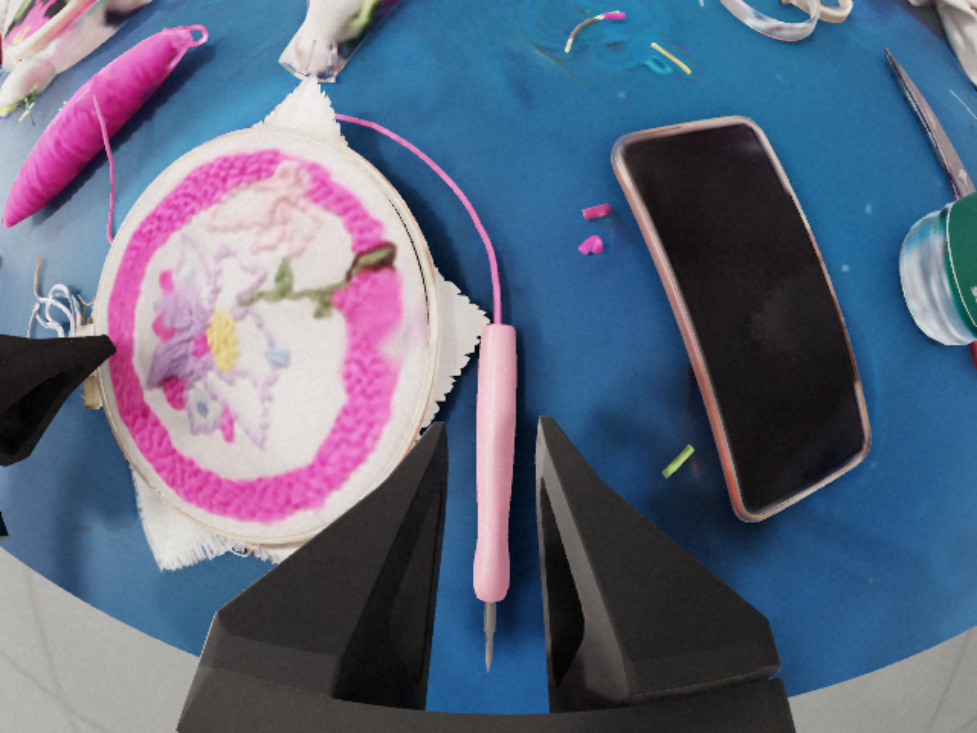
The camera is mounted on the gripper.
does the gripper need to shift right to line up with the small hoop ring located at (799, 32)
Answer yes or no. yes
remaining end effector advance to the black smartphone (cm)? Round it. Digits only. 5
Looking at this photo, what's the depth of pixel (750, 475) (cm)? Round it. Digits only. 15
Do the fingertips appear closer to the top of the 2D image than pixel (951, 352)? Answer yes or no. no
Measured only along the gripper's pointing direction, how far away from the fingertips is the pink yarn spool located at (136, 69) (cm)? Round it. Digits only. 13
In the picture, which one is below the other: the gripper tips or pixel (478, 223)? the gripper tips
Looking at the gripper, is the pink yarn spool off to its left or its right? left
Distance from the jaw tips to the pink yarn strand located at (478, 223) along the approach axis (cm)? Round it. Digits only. 8
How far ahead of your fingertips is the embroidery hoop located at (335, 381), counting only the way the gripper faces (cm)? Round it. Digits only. 4
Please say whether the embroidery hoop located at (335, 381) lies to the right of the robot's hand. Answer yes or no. no
